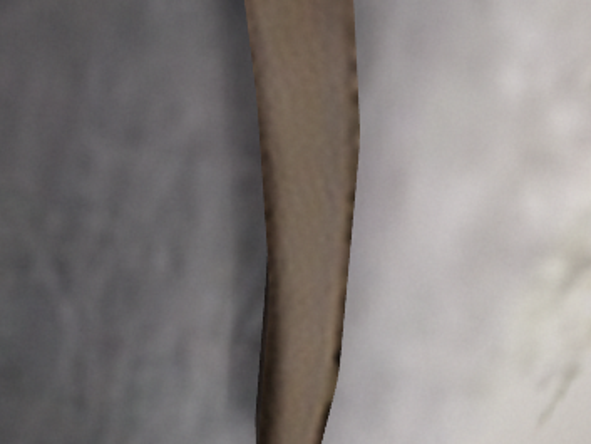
Question: what is distance of pixel <317, 92> to the camera
Answer: around 9.6 cm

Question: Distance of pixel <303, 309> from the lens?
Answer: around 10.9 cm

Question: What's the depth of pixel <278, 222> in this frame?
Answer: around 10.3 cm

